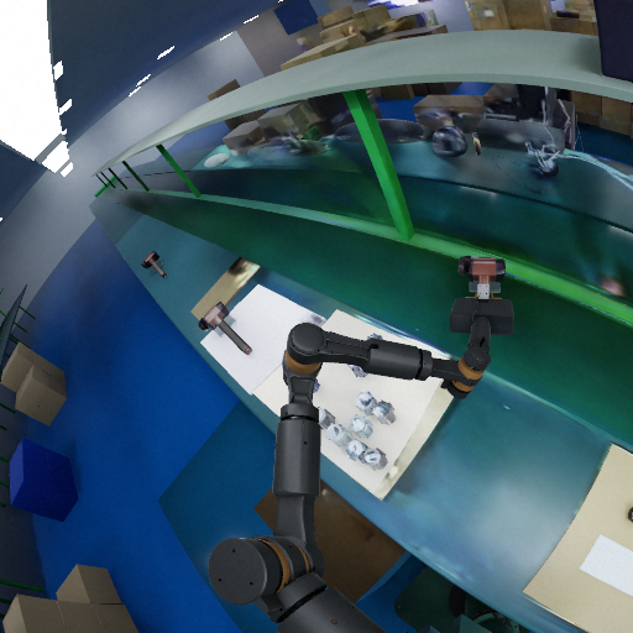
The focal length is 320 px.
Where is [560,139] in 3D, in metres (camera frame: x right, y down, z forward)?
(1.017, -0.739, 0.926)

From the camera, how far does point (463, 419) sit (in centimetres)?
68.9

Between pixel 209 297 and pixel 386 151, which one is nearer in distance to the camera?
pixel 386 151

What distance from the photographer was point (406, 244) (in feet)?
3.647

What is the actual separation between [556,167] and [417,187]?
2.071ft

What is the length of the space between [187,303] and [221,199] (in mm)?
987

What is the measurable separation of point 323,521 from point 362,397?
0.548 metres

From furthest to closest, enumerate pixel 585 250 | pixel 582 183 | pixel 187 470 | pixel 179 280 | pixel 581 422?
1. pixel 187 470
2. pixel 179 280
3. pixel 582 183
4. pixel 585 250
5. pixel 581 422

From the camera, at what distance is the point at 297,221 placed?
150.4 centimetres

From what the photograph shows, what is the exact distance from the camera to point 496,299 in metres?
0.661

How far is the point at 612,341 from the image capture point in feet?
1.947

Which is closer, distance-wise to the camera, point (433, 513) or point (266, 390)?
point (433, 513)

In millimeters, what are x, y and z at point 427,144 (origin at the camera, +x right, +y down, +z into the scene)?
(576, -898, 1447)

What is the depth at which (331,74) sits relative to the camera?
25.42 inches

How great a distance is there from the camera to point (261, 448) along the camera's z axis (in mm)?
1729

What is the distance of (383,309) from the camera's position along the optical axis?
0.993m

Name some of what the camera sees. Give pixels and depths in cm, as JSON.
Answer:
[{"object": "cardboard", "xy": [435, 412], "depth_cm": 72.6}, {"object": "white label sheet", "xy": [599, 544], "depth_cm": 36.2}]

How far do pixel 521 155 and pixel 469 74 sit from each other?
107.1 centimetres
